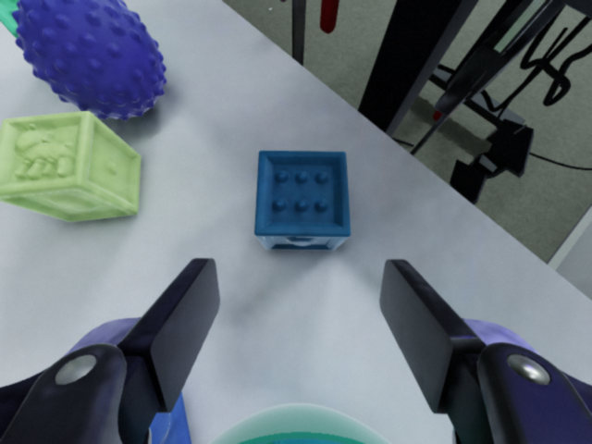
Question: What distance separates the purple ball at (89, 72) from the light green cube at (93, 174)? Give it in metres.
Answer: 0.066 m

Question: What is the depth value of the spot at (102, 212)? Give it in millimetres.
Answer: 178 mm, roughly.

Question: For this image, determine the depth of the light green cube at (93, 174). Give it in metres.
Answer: Roughly 0.150 m.

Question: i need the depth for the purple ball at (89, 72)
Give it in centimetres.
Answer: I'd say 14.9 cm.

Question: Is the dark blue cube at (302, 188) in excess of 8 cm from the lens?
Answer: Yes

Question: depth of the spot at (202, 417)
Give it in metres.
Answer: 0.149 m.

